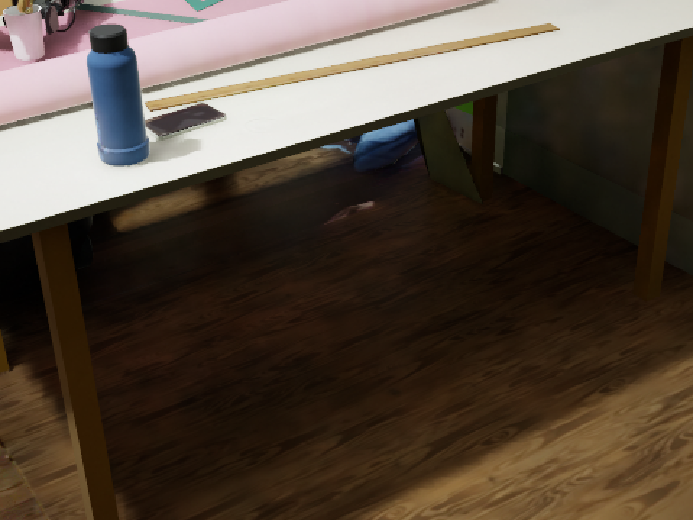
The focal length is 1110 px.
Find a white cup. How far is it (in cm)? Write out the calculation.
Location: (26, 35)
Edge pixels: (8, 34), (43, 30)
Size in the image = √((43 − 8)² + (34 − 30)²) = 35 px
True size ≈ 7.6 cm
Distance = focal length × true size / size in the image = 1110 × 7.6 / 35 = 241.0 cm
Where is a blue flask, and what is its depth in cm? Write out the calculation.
Location: (112, 145)
Edge pixels: (111, 53), (126, 166)
Size in the image = √((126 − 111)² + (166 − 53)²) = 114 px
True size ≈ 21.0 cm
Distance = focal length × true size / size in the image = 1110 × 21.0 / 114 = 204.5 cm
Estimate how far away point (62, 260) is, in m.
2.094
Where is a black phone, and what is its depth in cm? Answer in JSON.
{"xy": [187, 118], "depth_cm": 219.5}
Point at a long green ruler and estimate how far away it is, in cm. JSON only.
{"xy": [196, 21], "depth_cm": 271.6}
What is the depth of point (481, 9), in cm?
275.5
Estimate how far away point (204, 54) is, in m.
2.380
